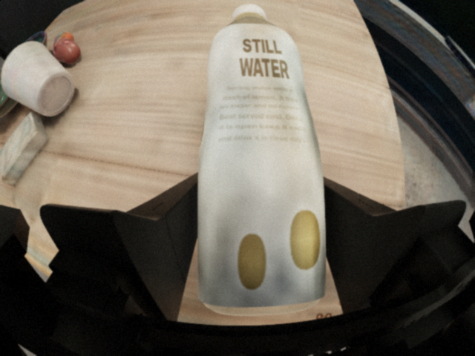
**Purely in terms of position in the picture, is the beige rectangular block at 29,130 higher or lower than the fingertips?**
higher

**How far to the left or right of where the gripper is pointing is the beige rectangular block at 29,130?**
left 10.9 in

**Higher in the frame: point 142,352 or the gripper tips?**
the gripper tips

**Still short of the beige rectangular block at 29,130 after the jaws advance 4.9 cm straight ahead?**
yes

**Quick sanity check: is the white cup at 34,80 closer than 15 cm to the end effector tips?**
no

